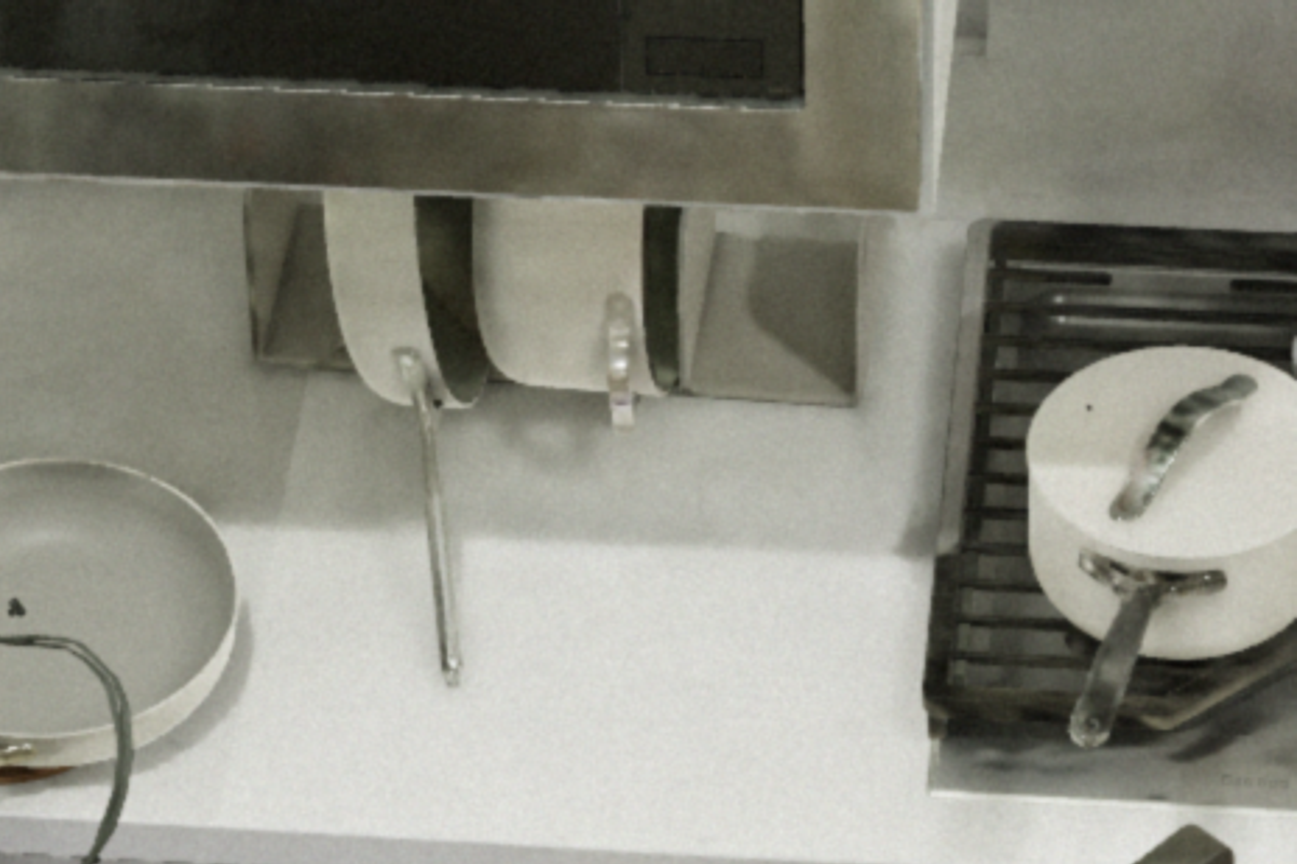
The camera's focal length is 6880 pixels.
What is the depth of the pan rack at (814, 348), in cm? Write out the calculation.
Real span: about 14.3 cm
Edge pixels: (679, 301), (877, 312)
Span in the image = sqrt((877 - 679)^2 + (312 - 301)^2) = 198 px
Depth = focal length * real span / span in the image = 6880 * 14.3 / 198 = 496.9 cm
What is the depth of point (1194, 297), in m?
4.84
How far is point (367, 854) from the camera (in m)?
4.54
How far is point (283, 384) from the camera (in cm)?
484.2
